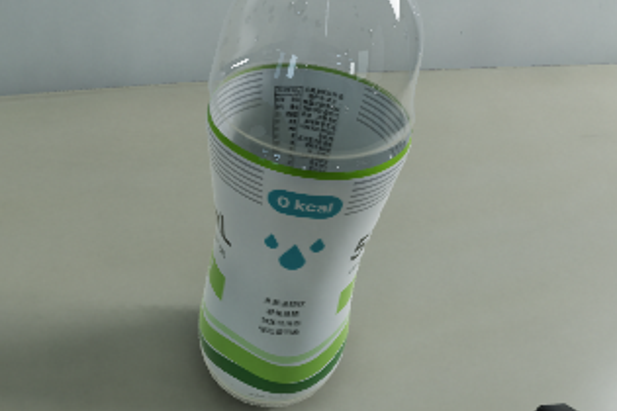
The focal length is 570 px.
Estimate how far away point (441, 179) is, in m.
0.406
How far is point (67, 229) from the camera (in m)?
0.324
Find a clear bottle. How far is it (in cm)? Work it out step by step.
Position in the image: (275, 175)
Opposite edges: (207, 136), (401, 167)
Apparent size = √((401 - 207)² + (167 - 136)²) = 196 px
True size ≈ 6.1 cm
Depth = focal length · true size / apparent size = 570 · 6.1 / 196 = 17.7 cm
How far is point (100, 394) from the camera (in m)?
0.234
